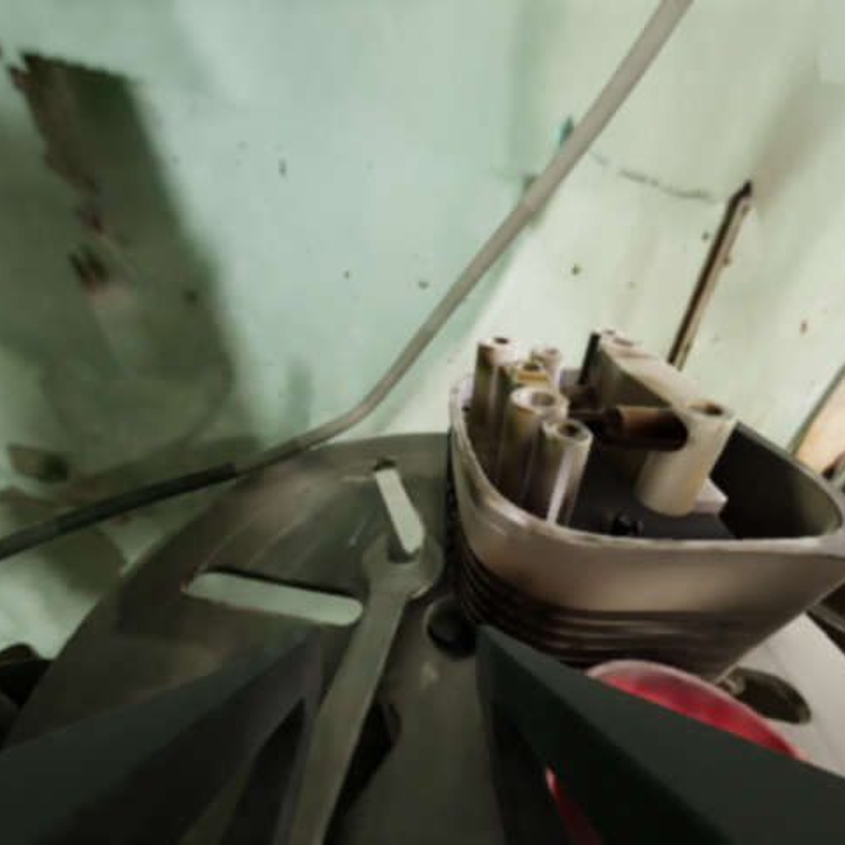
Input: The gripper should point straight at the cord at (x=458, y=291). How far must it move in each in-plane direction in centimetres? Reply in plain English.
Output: Shift 2.9cm right and 11.6cm up.
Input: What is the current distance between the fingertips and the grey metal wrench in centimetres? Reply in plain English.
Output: Looks like 4.5cm.
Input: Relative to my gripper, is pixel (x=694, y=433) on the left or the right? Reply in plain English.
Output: Confirmed: right.
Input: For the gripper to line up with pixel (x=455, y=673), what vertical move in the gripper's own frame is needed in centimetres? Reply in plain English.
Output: Estimate: 3.3cm down.
